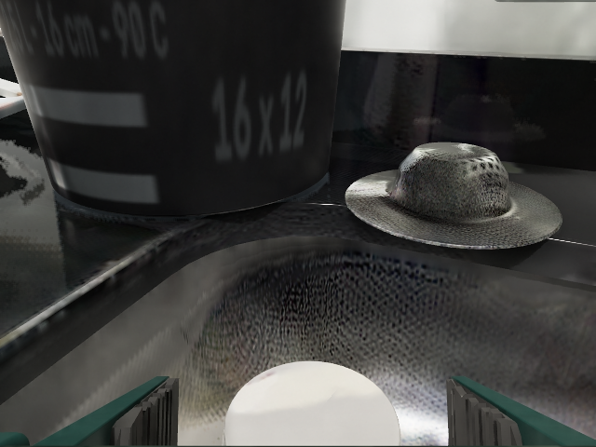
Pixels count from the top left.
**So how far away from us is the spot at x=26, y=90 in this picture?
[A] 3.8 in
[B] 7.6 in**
B

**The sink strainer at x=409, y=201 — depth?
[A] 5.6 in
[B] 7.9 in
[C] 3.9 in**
B

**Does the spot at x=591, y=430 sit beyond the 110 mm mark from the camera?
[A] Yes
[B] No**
A

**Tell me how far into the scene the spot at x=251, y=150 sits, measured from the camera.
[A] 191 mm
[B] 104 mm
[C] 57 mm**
A

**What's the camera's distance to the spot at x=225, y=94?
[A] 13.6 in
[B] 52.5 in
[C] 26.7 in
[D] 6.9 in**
D

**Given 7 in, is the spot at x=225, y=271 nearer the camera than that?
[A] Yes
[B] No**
B

